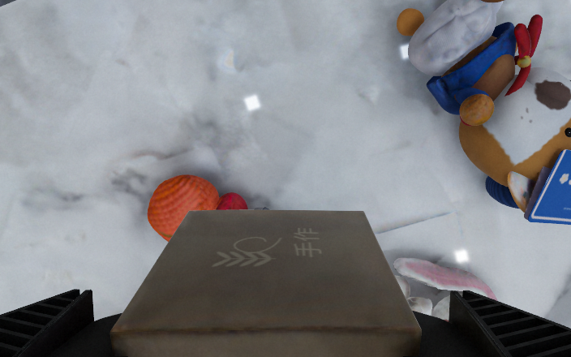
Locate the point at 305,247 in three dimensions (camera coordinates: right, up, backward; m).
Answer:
(0.005, -0.018, -0.100)

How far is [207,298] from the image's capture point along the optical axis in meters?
0.079

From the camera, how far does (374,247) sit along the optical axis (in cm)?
10.0

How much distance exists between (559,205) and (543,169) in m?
0.023

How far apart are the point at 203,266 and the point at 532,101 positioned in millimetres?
168

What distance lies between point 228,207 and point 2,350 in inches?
6.21

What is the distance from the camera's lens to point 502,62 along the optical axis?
17.8 cm

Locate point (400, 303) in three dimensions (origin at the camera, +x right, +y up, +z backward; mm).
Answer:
(23, -25, -77)

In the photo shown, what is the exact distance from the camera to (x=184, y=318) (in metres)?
0.073

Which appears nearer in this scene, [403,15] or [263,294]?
[263,294]

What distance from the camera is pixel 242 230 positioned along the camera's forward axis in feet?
0.359

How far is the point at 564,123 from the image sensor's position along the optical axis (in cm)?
17.7

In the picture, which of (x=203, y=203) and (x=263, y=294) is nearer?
(x=263, y=294)

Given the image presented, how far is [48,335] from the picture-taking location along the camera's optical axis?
0.072 meters

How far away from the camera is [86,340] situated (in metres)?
0.079

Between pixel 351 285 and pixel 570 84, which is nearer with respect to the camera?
pixel 351 285
